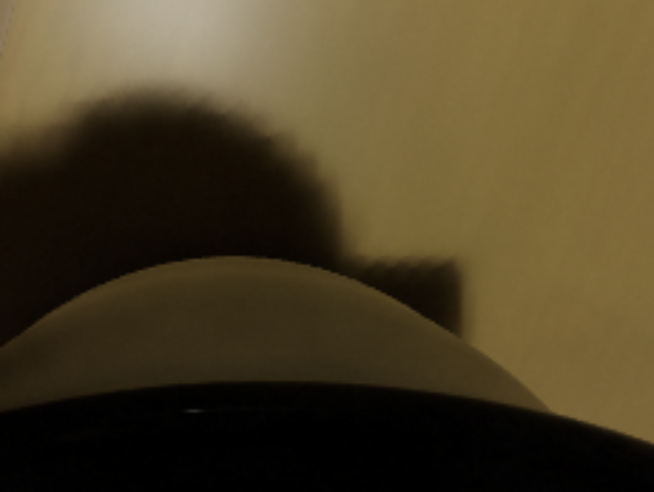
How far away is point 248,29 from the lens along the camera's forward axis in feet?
0.615

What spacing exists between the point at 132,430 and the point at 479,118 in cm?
18.5

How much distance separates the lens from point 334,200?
20.6 cm

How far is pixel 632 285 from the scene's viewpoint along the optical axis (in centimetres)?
23.7

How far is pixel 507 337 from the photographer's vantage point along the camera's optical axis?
0.231 metres

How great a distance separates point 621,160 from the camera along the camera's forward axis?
0.740 ft

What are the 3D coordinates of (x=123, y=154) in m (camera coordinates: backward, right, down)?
(-0.187, -0.075, -0.034)

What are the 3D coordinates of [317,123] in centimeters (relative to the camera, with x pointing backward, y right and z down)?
(-19.9, -0.6, -4.5)

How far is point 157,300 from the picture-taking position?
0.123m

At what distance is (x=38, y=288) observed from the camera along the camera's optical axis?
0.623 ft

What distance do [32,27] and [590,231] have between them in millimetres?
217

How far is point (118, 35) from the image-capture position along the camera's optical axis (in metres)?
0.178

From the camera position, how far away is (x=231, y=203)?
0.651 feet

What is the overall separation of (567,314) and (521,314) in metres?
0.018

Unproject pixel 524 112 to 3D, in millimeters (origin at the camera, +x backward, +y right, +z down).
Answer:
(-214, 68, -50)

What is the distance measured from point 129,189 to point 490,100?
0.135 meters
